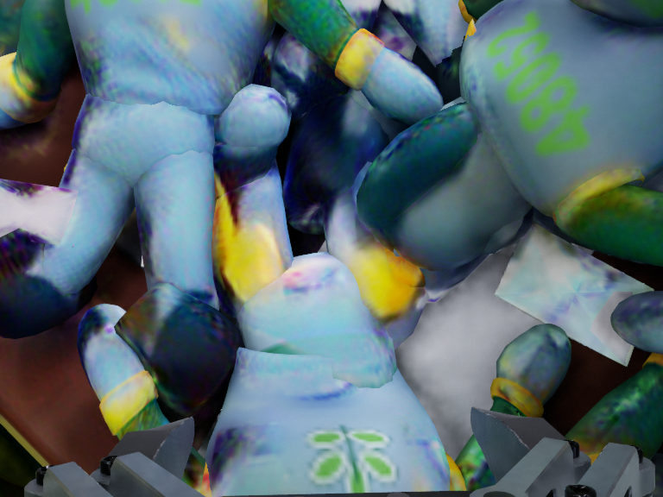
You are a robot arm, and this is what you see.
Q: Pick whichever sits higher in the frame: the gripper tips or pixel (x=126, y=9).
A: pixel (x=126, y=9)
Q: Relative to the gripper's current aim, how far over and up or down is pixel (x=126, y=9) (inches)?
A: 3.1 in left; 5.8 in up
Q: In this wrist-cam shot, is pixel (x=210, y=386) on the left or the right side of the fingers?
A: left
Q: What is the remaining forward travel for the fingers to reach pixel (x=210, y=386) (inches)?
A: 1.3 in
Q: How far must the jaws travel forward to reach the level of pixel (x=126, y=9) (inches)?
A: 1.6 in
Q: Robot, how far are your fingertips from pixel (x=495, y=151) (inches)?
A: 4.4 in
